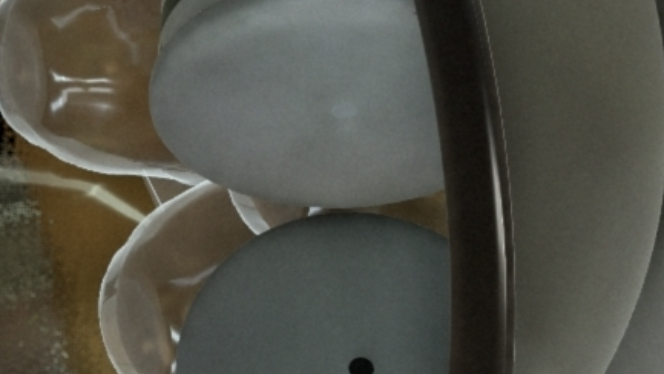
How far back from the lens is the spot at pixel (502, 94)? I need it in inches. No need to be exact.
8 in from the camera.
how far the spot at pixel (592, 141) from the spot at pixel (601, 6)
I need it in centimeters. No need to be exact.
About 2 cm, straight-line.
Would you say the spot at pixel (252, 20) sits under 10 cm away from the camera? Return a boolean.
false
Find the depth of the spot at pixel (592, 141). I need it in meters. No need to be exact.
I'd say 0.22 m.
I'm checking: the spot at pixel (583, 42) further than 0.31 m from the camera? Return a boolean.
false
